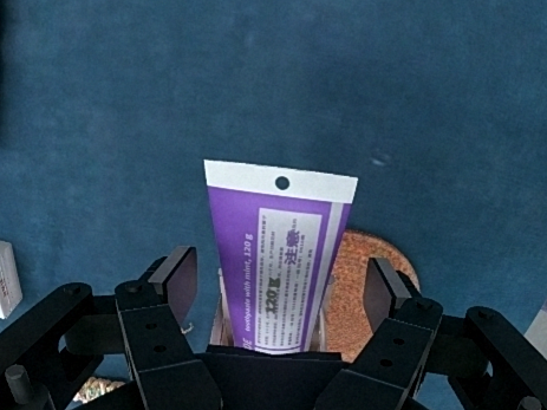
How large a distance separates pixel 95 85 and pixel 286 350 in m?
0.218

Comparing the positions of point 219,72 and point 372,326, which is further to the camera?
point 219,72

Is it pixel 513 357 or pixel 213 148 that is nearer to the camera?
pixel 513 357

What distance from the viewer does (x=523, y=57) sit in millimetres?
219

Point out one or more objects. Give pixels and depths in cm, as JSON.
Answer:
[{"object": "toothpaste tube", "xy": [285, 214], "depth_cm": 12.9}]

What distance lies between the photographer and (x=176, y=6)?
0.725ft

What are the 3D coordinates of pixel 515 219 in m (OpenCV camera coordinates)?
(0.203, 0.010, 0.274)

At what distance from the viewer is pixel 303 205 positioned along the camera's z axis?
0.128 metres

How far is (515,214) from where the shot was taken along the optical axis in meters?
0.272

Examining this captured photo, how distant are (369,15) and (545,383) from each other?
225 mm

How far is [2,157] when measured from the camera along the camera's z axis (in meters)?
0.269

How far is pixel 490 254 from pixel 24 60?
413 mm

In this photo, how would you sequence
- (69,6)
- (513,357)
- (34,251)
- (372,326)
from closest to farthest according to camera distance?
(513,357), (372,326), (69,6), (34,251)

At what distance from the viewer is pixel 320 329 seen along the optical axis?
0.153 meters

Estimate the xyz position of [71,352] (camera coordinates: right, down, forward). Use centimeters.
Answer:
(-6.2, 4.4, 9.8)

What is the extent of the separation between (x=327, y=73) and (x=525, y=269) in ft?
0.826

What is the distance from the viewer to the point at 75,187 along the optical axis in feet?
0.914

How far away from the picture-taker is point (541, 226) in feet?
0.905
